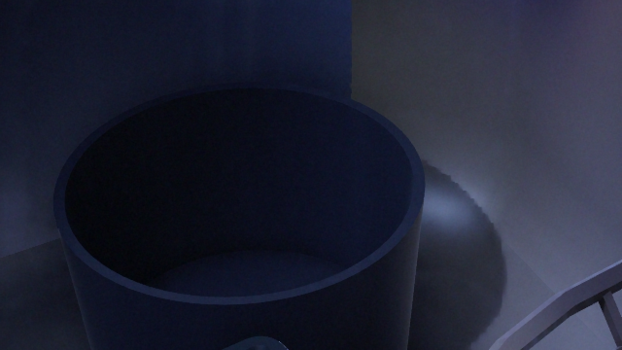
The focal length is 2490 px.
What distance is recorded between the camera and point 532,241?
700 mm

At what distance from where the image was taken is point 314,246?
71.3 cm

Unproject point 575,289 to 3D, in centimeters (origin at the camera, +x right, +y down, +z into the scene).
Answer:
(2.8, 1.2, 26.4)

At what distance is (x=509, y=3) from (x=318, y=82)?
0.066m

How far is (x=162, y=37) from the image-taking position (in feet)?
2.351

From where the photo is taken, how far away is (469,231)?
71.5 cm

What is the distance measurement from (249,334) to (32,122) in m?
0.120

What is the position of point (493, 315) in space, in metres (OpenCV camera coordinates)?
(0.051, 0.039, 0.694)

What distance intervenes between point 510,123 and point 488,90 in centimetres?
1.1

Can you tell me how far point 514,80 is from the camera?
698 millimetres

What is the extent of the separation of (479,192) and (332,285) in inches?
4.21

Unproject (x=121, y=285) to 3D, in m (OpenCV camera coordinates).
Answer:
(-0.047, 0.028, 0.624)

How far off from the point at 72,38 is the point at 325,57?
0.073m

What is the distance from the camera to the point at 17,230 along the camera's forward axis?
0.715 metres

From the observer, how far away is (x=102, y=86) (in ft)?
2.343

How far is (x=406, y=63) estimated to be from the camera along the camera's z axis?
712mm

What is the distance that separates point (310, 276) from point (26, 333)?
82 millimetres

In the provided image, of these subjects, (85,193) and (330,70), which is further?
(330,70)

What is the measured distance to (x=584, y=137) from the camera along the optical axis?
2.212ft
